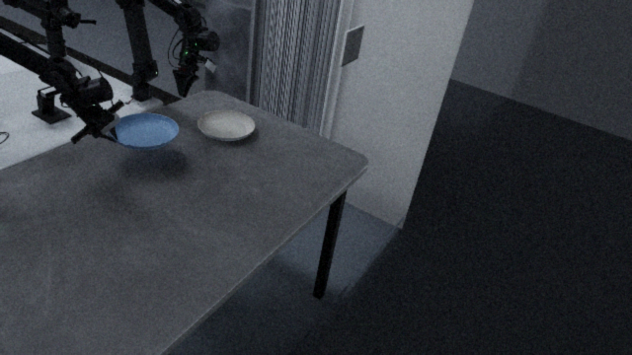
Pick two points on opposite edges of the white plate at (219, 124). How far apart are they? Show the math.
Physical span ≈ 19.7 cm
Opposite edges: (197, 125), (254, 125)
Span in the image = 254 - 197 = 57 px
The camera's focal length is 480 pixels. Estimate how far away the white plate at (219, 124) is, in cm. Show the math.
Distance from the camera = focal length * physical span / span in the image = 480 * 19.7 / 57 = 165.9 cm
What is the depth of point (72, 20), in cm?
178.7
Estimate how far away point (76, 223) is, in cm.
120.9
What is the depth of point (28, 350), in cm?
91.3
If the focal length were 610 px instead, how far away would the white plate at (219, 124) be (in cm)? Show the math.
Distance from the camera = focal length * physical span / span in the image = 610 * 19.7 / 57 = 210.8 cm
